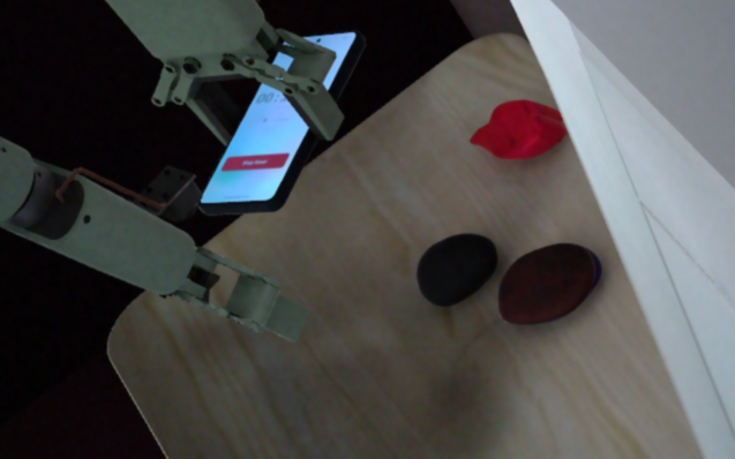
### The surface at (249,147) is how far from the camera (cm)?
175 centimeters

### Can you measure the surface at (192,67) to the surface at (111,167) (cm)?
139 centimeters

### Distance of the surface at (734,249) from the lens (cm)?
107 centimeters

